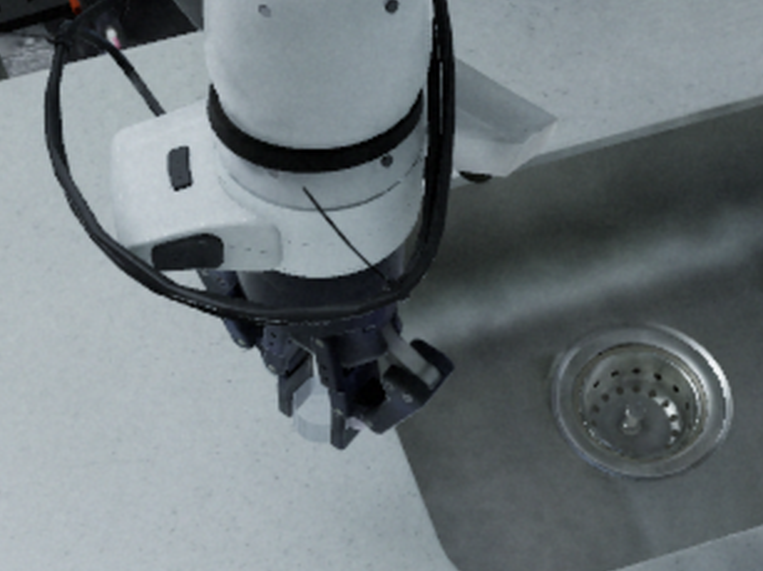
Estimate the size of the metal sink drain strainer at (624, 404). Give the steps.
Actual span ≈ 7.9 cm
Edge pixels: (579, 404), (700, 404)
Span in pixels = 700 − 579 = 121 px
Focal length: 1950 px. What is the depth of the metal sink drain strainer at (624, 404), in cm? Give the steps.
Depth = focal length × actual span / span in pixels = 1950 × 7.9 / 121 = 127.3 cm
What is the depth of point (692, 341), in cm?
128.2
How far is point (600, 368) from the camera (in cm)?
127.5
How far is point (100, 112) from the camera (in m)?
1.171
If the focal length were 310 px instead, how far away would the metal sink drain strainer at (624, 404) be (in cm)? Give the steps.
Depth = focal length × actual span / span in pixels = 310 × 7.9 / 121 = 20.2 cm
